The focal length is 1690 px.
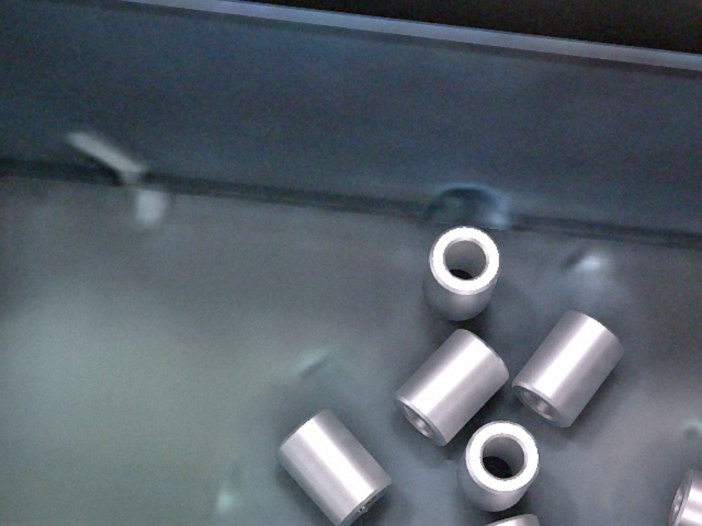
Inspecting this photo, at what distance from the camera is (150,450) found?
357 mm

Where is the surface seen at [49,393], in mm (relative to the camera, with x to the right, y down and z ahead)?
(-64, 28, 360)

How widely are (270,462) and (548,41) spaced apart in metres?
0.107

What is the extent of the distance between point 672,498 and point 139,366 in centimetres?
11.7

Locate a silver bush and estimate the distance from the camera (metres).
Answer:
[323, 468], 0.343 metres

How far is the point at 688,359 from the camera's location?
0.368 metres

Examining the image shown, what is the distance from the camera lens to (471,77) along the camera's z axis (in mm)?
331

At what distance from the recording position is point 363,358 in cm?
36.5

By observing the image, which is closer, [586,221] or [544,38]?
[544,38]

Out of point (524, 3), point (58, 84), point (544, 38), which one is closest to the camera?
point (544, 38)

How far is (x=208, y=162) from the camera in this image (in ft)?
1.206

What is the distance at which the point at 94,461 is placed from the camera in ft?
1.169

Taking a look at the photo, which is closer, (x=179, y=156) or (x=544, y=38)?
(x=544, y=38)

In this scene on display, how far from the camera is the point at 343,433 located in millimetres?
347

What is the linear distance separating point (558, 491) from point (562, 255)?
5.3cm

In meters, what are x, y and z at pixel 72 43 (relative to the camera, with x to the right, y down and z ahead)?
(-0.055, -0.044, 0.335)

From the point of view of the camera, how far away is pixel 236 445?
35.8 centimetres

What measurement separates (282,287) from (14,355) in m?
0.059
